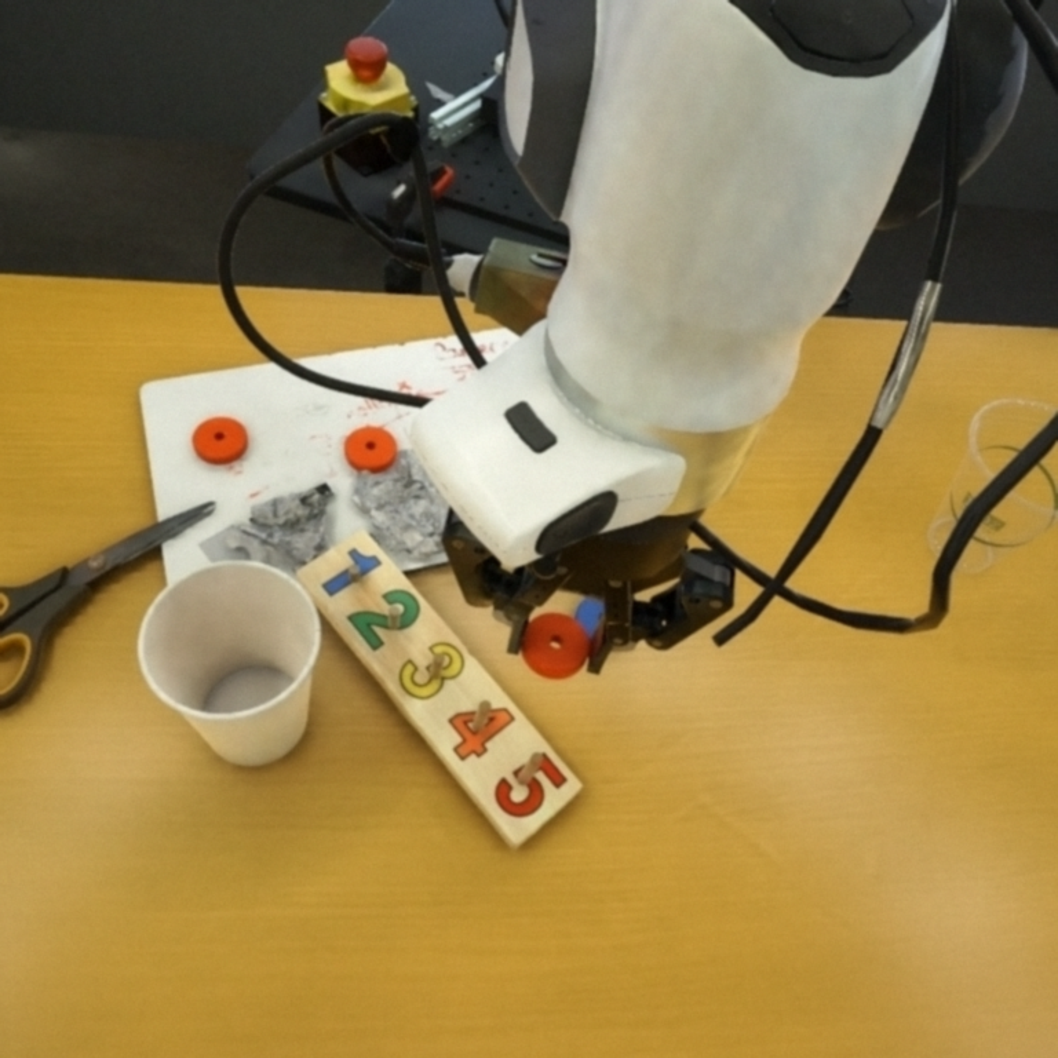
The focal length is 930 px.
A gripper closing on the white cup at [222, 666] needs an opening of about 10.4 cm.
In reality, the wooden number peg board at [456, 704] is 5.4 cm wide.
In camera coordinates, the small grey crumpled tape at [294, 543] has a depth of 60.2 cm.
Seen from the camera, of the large grey crumpled tape at [401, 525] and the red disc at [544, 628] the further one is the large grey crumpled tape.
Measured from the camera, the white cup at [222, 666] is 55.2 cm away.
The true length of the wooden number peg board at [456, 704], not its pixel size, is 21.5 cm.
